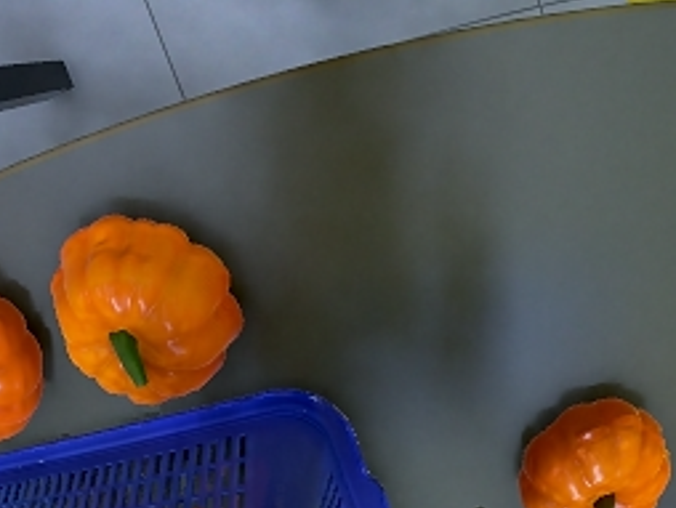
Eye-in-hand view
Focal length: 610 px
**The orange pumpkin at x=573, y=474 from the surface at x=134, y=134, distance? I need it in centimetres. Roughly is fine.**
25

**Estimate the distance from the camera to the surface at x=632, y=19. I need it in centimetres. Roughly is fine.**
23

**What's the depth to the surface at x=379, y=269? I need it in centimetres. Roughly is fine.**
26

**How far does the blue plastic basket at x=299, y=432 lie from the point of view of this shot? I need it in centimetres. Roughly is fine.**
27

**Given 55 cm, is the surface at x=134, y=134 nearer the camera than that? True or false?**
True

